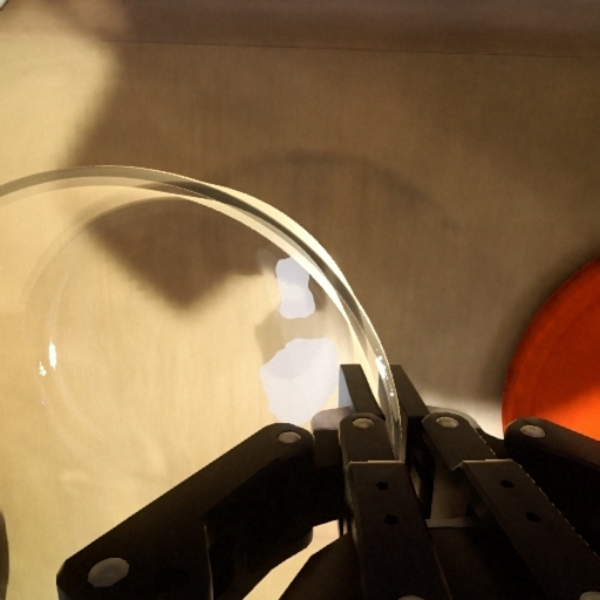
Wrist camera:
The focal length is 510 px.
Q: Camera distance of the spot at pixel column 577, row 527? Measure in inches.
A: 5 inches
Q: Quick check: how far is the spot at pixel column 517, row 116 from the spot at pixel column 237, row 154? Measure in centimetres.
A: 11 centimetres
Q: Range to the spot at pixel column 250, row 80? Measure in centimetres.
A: 20 centimetres
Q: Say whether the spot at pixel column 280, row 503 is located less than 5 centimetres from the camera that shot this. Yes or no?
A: no
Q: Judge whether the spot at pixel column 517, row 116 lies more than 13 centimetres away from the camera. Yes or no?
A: yes
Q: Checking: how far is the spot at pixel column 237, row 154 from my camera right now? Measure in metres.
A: 0.21 metres
